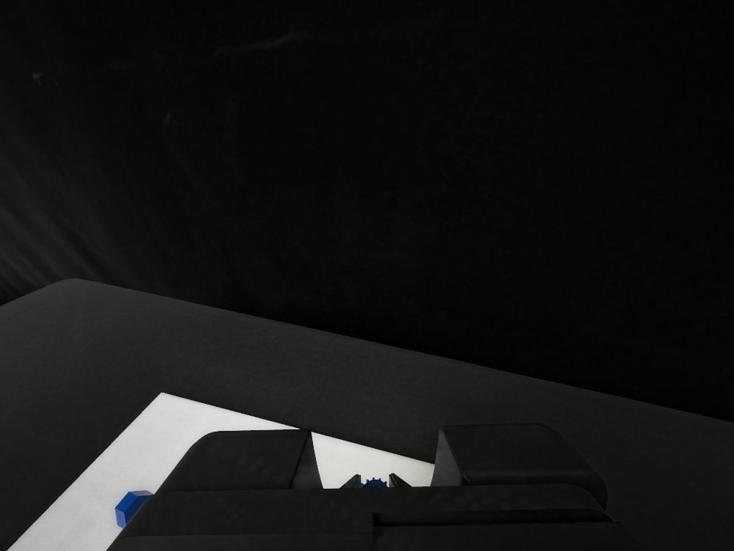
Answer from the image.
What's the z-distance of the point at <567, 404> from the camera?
about 26.2 cm
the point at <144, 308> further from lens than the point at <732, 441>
yes
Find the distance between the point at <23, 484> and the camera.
about 21.4 cm
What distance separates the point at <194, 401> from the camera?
about 26.6 cm
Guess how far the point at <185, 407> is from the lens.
about 26.1 cm
